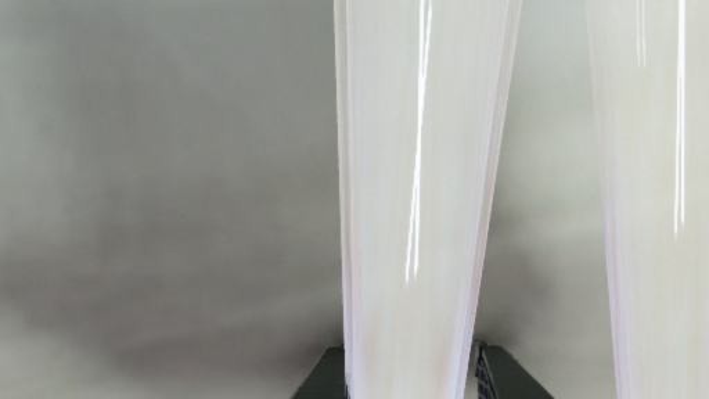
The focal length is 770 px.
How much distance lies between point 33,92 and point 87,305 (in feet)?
0.101

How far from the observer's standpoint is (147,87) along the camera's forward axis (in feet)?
0.247

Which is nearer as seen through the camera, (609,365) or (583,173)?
(583,173)

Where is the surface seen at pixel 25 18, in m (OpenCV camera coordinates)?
(-0.030, -0.017, 0.070)

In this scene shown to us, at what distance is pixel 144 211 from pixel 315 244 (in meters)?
0.019

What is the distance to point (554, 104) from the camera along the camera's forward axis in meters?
0.077

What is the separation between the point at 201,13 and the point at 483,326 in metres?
0.053

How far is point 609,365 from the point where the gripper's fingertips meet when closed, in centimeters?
2.8

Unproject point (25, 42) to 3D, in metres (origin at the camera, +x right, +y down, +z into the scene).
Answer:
(-0.031, -0.015, 0.072)

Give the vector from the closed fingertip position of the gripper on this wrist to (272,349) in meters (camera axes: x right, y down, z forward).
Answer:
(-0.017, 0.000, 0.001)

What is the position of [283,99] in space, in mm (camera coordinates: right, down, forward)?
(-7, -10, 76)

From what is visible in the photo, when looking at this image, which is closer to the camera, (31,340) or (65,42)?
(65,42)

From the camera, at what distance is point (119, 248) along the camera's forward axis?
0.292 ft

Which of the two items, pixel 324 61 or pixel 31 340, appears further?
pixel 31 340

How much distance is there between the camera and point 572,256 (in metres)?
0.090

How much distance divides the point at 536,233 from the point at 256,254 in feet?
0.106

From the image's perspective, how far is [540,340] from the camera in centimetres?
10.0

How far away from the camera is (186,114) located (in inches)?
3.04

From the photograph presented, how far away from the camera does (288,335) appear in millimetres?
99

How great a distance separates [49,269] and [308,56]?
4.3 cm

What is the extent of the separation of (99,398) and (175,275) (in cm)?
2.8

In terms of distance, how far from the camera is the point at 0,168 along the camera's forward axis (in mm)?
81

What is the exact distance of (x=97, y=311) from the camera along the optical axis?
0.096m

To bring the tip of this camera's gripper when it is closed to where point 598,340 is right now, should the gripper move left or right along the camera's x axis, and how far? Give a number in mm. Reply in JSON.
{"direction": "right", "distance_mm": 26}
